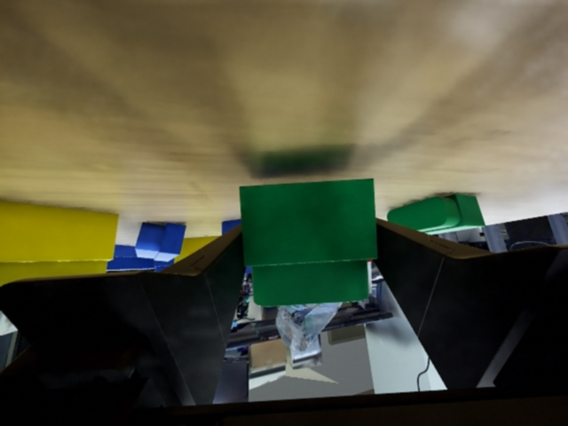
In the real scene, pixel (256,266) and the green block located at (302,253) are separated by 2 cm, point to point.
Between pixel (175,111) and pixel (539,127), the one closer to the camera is pixel (175,111).
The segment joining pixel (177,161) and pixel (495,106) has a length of 14 cm.
